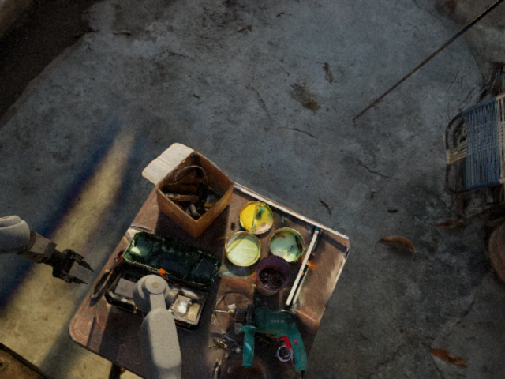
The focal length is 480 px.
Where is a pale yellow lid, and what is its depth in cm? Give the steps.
Location: (244, 255)
Endpoints: (225, 249), (261, 249)
Apparent size = 261 - 225 = 36 px
Real size: about 13.5 cm
Depth = focal length * real size / apparent size = 480 * 13.5 / 36 = 180.0 cm
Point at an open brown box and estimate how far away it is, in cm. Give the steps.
Location: (211, 198)
Endpoints: (155, 158), (218, 215)
Apparent size = sqrt((218 - 155)^2 + (215 - 158)^2) = 85 px
Real size: about 30.2 cm
Depth = focal length * real size / apparent size = 480 * 30.2 / 85 = 170.5 cm
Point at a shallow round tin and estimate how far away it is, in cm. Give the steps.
Location: (274, 245)
Endpoints: (271, 236), (303, 252)
Apparent size = sqrt((303 - 271)^2 + (252 - 236)^2) = 36 px
Real size: about 13.4 cm
Depth = focal length * real size / apparent size = 480 * 13.4 / 36 = 178.7 cm
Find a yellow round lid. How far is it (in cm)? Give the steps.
Location: (252, 214)
Endpoints: (239, 217), (272, 217)
Apparent size = 272 - 239 = 33 px
Real size: about 12.8 cm
Depth = focal length * real size / apparent size = 480 * 12.8 / 33 = 186.2 cm
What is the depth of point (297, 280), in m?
1.735
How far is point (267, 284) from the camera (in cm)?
166.7
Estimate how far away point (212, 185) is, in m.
1.818
